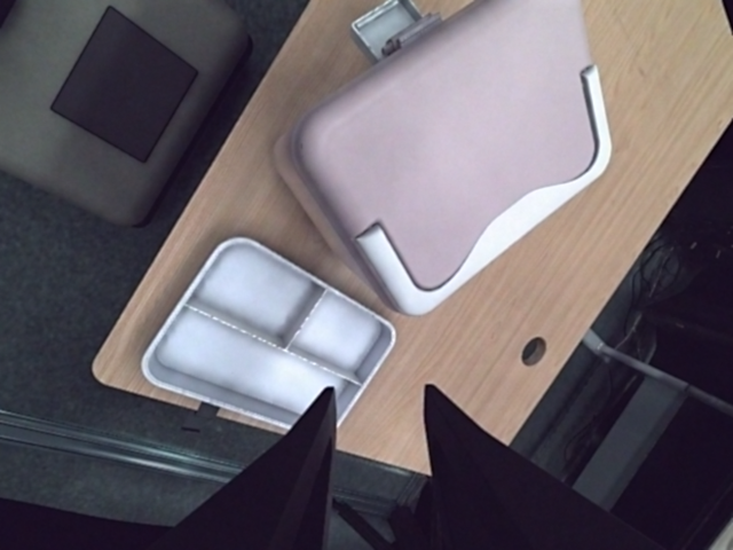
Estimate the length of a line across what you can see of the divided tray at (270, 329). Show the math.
Real size ≈ 22.0 cm
Opposite edges: (180, 298), (354, 402)
Size in the image = sqrt((354 - 180)^2 + (402 - 298)^2) = 203 px
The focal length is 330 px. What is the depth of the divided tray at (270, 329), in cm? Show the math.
Distance from the camera = focal length * real size / size in the image = 330 * 22.0 / 203 = 35.8 cm
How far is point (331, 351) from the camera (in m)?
0.388
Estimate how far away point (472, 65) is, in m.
0.194
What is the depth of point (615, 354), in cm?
154.5
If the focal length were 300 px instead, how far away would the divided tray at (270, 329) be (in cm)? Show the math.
Distance from the camera = focal length * real size / size in the image = 300 * 22.0 / 203 = 32.5 cm
